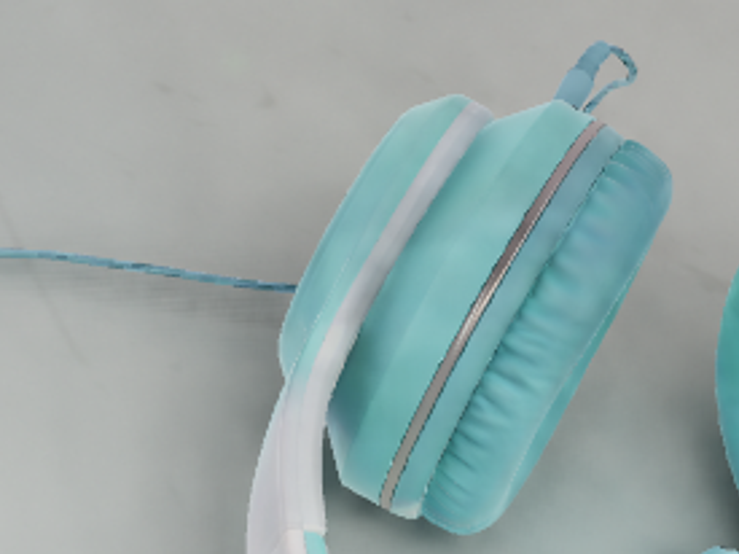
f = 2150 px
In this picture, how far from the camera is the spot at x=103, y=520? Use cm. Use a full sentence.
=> Relative to the camera, the spot at x=103, y=520 sits at a depth of 40.1 centimeters.
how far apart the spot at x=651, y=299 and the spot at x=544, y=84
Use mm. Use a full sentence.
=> In the real scene, the spot at x=651, y=299 and the spot at x=544, y=84 are separated by 86 millimeters, point to point.
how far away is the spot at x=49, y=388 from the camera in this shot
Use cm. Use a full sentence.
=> In this image, the depth of the spot at x=49, y=388 is roughly 42.4 centimeters.
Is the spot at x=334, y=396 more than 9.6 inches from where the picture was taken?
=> yes
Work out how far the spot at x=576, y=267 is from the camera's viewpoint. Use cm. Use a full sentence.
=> The camera sees the spot at x=576, y=267 at a depth of 38.0 centimeters.
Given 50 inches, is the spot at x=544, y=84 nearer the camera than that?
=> yes
